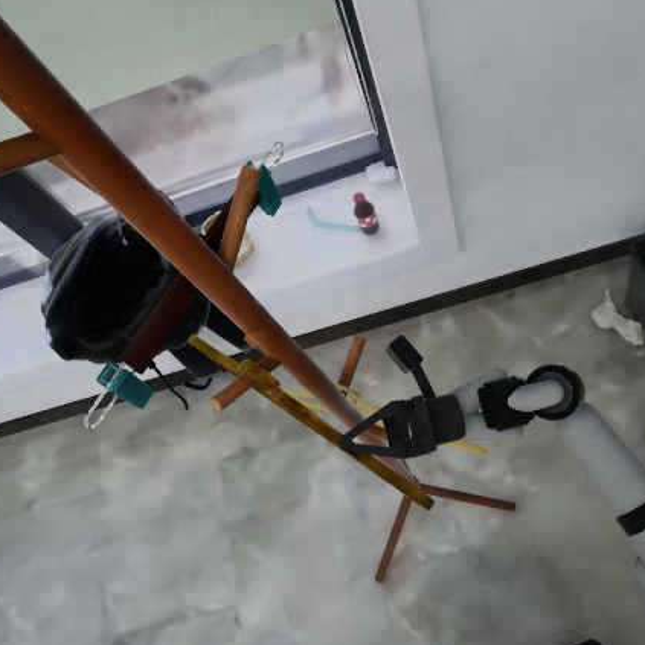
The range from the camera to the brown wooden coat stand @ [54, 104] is 0.39 metres.
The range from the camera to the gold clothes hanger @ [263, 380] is 0.71 metres.
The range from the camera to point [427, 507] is 0.76 metres.
